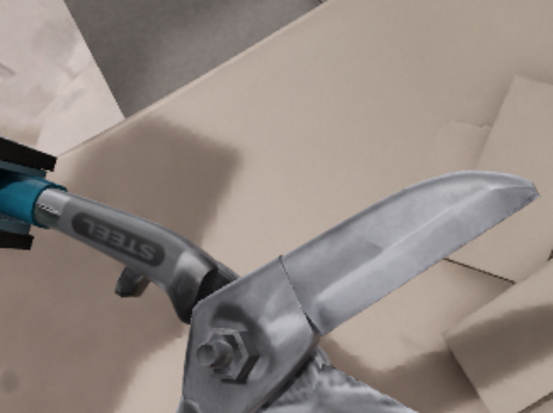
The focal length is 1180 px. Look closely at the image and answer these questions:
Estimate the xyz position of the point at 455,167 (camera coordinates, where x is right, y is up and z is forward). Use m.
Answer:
(0.064, 0.014, 0.422)

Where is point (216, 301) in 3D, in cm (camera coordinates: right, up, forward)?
(-1.5, -2.4, 29.9)

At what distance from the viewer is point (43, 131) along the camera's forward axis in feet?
4.64

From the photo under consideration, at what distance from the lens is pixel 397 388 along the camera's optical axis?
0.40 metres

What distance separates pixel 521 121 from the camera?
16.33 inches

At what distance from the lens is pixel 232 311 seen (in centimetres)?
29.7

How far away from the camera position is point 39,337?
1.446 ft

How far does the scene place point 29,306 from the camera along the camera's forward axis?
1.467 ft

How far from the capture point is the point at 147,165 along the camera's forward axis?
1.500ft

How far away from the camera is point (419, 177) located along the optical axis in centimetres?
42.4

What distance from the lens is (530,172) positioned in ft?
1.33

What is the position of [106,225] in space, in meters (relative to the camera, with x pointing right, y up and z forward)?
(-0.045, -0.005, 0.316)
